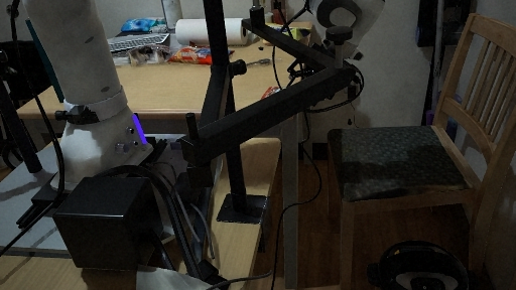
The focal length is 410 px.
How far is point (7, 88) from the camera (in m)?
2.139
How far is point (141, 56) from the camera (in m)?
1.571
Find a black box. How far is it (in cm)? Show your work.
Location: (126, 204)
Edge pixels: (55, 224), (163, 224)
Apparent span = 163 - 55 = 108 px
True span: about 16.7 cm
Distance = focal length * true span / apparent span = 410 * 16.7 / 108 = 63.4 cm
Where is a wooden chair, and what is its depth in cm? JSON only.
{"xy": [420, 155], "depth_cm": 138.8}
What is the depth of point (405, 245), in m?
1.350
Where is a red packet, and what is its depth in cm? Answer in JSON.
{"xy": [195, 59], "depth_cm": 150.6}
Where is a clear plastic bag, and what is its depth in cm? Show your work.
Location: (160, 56)
Edge pixels: (130, 56), (170, 51)
Apparent span = sqrt((170 - 130)^2 + (56 - 51)^2) = 40 px
True span: about 15.1 cm
Distance = focal length * true span / apparent span = 410 * 15.1 / 40 = 154.8 cm
